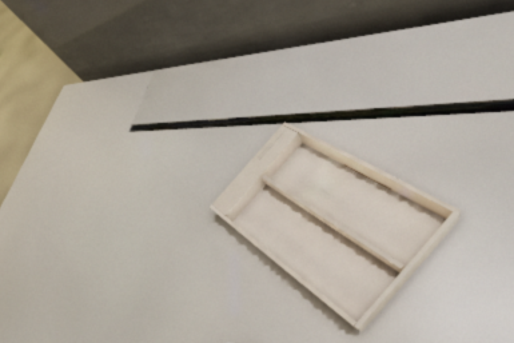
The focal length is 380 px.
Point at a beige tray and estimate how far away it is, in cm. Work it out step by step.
Pixel: (342, 208)
Edge pixels: (287, 270), (373, 166)
Size in pixels = √((373 − 287)² + (270 − 166)²) = 135 px
Actual size ≈ 18.2 cm
Distance from the camera = focal length × actual size / size in pixels = 380 × 18.2 / 135 = 51.2 cm
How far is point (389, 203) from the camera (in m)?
0.509
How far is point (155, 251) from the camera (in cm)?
66.4
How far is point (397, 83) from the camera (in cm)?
58.2
